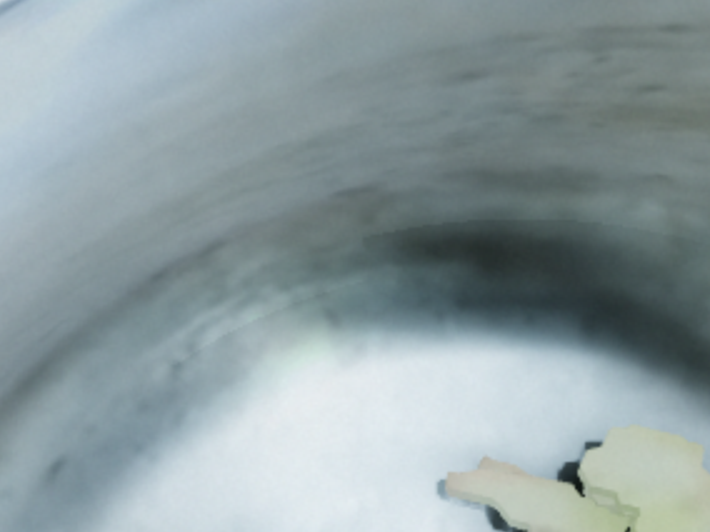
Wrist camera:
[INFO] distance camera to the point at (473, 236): 0.281 meters
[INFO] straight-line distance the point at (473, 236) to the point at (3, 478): 0.091 meters
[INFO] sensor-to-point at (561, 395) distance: 0.287 meters
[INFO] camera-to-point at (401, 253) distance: 0.281 meters
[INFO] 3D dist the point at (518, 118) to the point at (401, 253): 0.057 meters
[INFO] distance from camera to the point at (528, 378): 0.287 meters
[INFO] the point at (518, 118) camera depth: 0.229 meters
